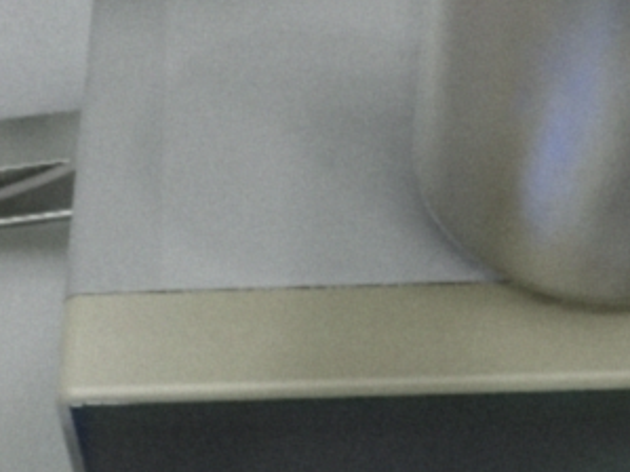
- Which is the closer of the two, point (601, 188) or the white power strip cable seen at (64, 167)? Answer in a sentence.
- Point (601, 188) is the nearer one.
- What's the camera depth reading for point (241, 190)? Answer in a sentence.
- The depth is 21.1 cm.
- How far does point (622, 112) sit from the white power strip cable seen at (64, 167)? Answer in a sentence.
- They're about 45.1 cm apart.
- What distance is point (163, 399) from the camera at? Answer in a sentence.
- I'd estimate 18.2 cm.
- How much distance separates the camera from point (622, 112)? Answer in a sentence.
- I'd say 15.6 cm.
- what depth is point (264, 441) at
Tell me briefly.
- 19.3 cm.
- What's the as-the-crow-flies distance from point (241, 190) to point (264, 441)? Answer in a sentence.
- They're about 4.8 cm apart.
- Please verify whether the lens is less than 10 cm from point (405, 283).
- no
